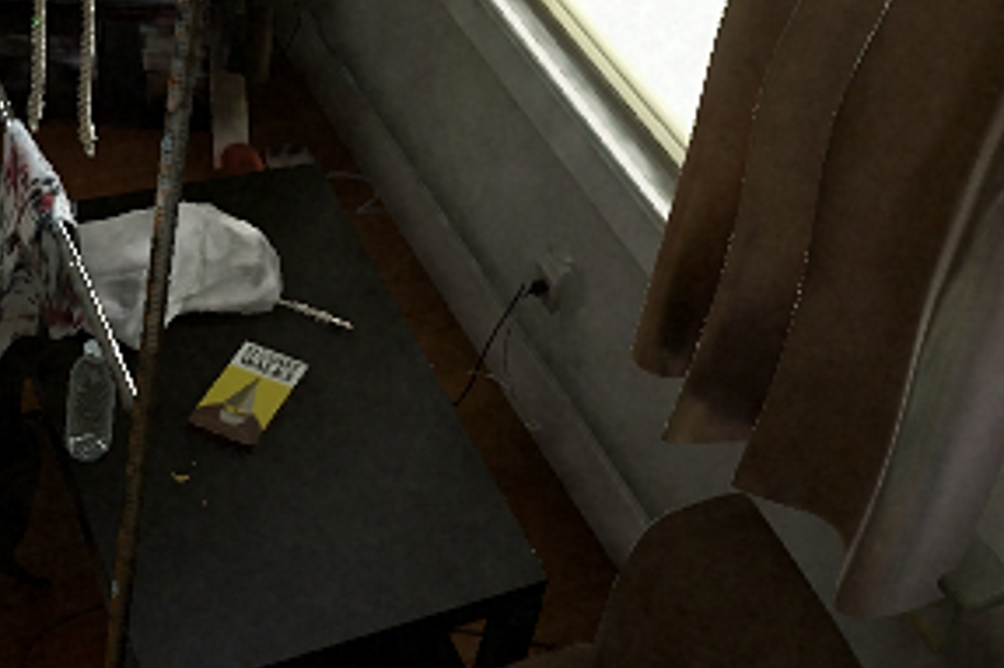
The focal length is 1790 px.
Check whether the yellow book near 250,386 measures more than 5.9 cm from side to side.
Yes.
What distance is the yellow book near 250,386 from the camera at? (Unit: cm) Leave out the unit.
262
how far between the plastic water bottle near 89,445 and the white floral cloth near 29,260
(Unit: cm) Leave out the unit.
33
